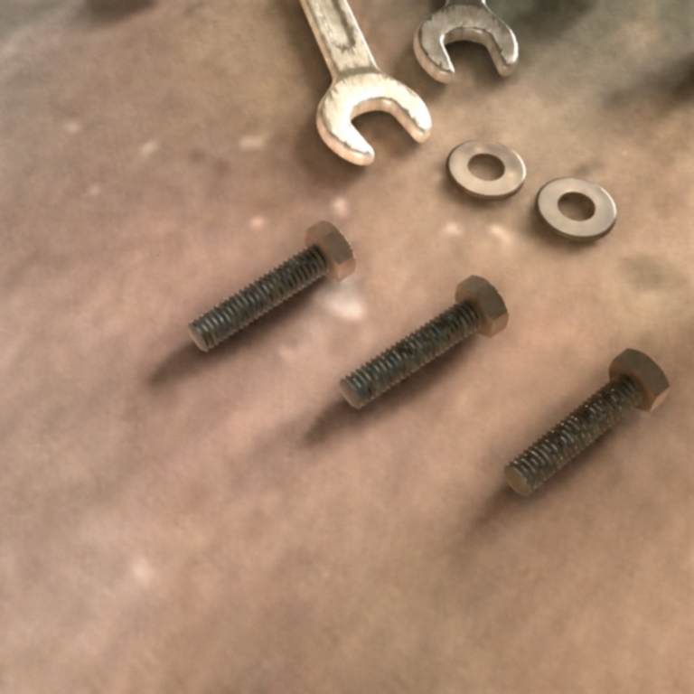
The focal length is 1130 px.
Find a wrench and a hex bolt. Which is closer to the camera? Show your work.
Wrench: at (480, 19), depth ≈ 36.3 cm
Hex bolt: at (412, 350), depth ≈ 28.4 cm
Depths: 28.4 < 36.3
Answer: hex bolt
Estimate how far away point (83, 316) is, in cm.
29.4
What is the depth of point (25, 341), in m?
0.289
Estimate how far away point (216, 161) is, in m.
0.328
